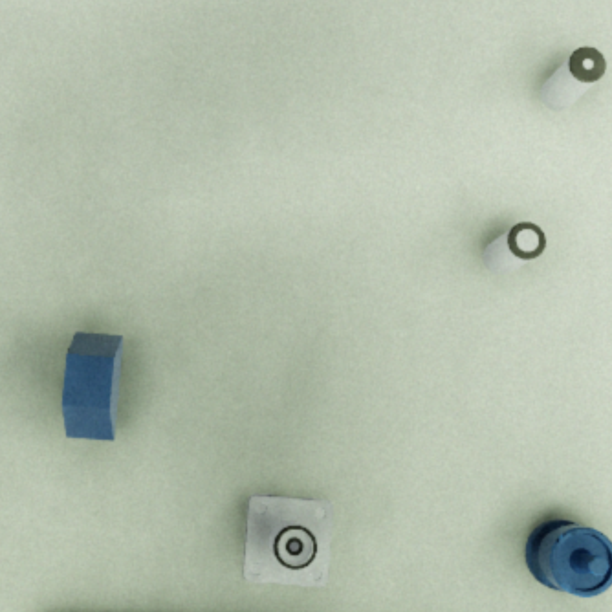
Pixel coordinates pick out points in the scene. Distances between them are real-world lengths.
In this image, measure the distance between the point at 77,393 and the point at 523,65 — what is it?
12.4 centimetres

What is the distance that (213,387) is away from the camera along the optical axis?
0.727 ft

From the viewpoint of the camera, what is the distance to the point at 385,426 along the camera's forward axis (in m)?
0.224

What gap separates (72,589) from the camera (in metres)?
0.213

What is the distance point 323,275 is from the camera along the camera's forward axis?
0.227m

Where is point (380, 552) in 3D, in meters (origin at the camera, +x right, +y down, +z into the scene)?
(0.015, 0.051, 0.220)

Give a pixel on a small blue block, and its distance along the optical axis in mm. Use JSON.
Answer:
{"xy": [90, 371], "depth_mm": 194}

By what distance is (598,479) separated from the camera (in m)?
0.228

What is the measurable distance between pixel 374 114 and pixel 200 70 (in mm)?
40

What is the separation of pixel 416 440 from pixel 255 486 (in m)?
0.036

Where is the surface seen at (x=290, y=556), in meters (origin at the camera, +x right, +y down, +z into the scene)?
(-0.003, 0.049, 0.204)

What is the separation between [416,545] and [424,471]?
0.015 metres

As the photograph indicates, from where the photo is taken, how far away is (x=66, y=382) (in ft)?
0.633

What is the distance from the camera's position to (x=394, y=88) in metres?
0.235

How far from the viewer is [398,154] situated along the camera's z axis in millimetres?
233
